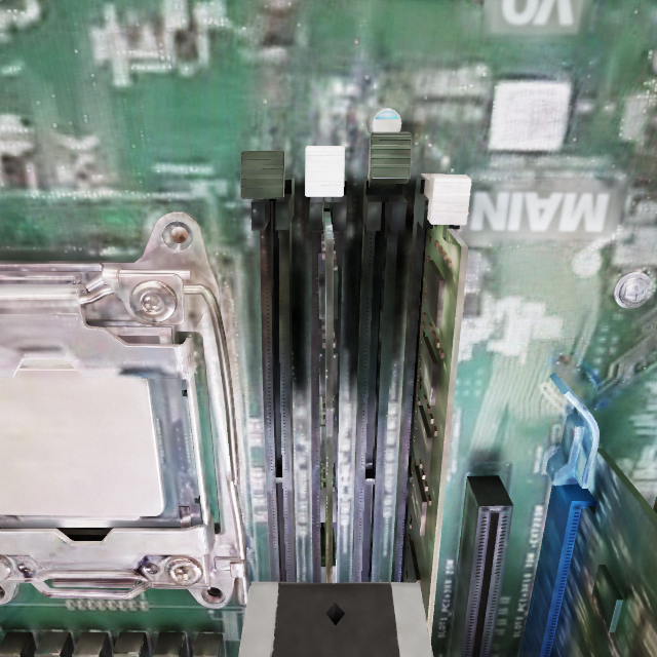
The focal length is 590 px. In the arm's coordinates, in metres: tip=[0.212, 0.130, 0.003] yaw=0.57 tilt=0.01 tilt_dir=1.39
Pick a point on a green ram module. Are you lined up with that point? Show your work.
Green ram module: at (436, 306)
Going straight down, the gripper lands at: (332, 492)
Gap right in the image ≈ 0.017 m
Gap up in the image ≈ 0.052 m
Image right, in the arm's axes = (cos(yaw), sin(yaw)) = (cos(0.57), sin(0.57)) = (0.842, 0.540)
Image up, in the arm's axes = (-sin(yaw), cos(yaw)) = (-0.540, 0.842)
Move = gap right * image right + gap up * image up = 0.017 * (0.842, 0.540) + 0.052 * (-0.540, 0.842) = (-0.014, 0.053) m
Goal = tip + move = (0.212, 0.130) + (-0.014, 0.053) = (0.198, 0.183) m
Length of the move = sqrt((-0.014)^2 + 0.053^2) = 0.055 m
Lined up (within 0.02 m)? 0.055 >= 0.02, so no
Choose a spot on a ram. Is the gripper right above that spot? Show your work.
Ram: at (329, 456)
Going straight down, the gripper lands at: (332, 492)
Gap right in the image ≈ -0.002 m
Gap up in the image ≈ 0.027 m
Image right, in the arm's axes = (cos(yaw), sin(yaw)) = (cos(0.57), sin(0.57)) = (0.842, 0.540)
Image up, in the arm's axes = (-sin(yaw), cos(yaw)) = (-0.540, 0.842)
Move = gap right * image right + gap up * image up = -0.002 * (0.842, 0.540) + 0.027 * (-0.540, 0.842) = (-0.016, 0.022) m
Goal = tip + move = (0.212, 0.130) + (-0.016, 0.022) = (0.196, 0.152) m
Length of the move = sqrt((-0.016)^2 + 0.022^2) = 0.027 m
Lined up (within 0.02 m)? 0.027 >= 0.02, so no
